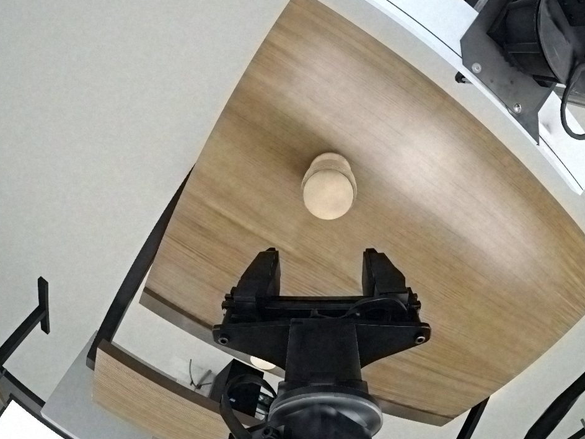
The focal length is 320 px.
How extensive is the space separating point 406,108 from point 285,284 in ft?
0.79

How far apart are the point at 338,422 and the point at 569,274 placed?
456mm

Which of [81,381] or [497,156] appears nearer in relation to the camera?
[497,156]

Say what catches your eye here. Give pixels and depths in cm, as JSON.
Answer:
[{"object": "light beige ball", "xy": [327, 194], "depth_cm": 24.0}]

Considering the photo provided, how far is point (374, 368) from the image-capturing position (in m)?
0.44

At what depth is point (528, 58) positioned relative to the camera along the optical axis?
198 millimetres

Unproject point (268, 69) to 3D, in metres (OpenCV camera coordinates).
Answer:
(-0.025, -0.139, 0.273)

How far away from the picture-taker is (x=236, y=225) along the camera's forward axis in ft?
1.16

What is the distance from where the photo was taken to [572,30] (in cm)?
14.4

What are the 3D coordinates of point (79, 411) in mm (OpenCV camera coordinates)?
(-1172, 1052, 1246)

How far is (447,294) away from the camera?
0.36 meters

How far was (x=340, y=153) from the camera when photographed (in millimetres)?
301

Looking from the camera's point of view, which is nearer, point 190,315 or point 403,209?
point 403,209

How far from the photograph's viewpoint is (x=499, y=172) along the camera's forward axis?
0.936ft

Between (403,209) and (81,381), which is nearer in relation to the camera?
(403,209)

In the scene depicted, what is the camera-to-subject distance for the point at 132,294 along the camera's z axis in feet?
1.22

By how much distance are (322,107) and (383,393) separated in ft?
1.51

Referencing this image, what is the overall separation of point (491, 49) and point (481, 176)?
134mm
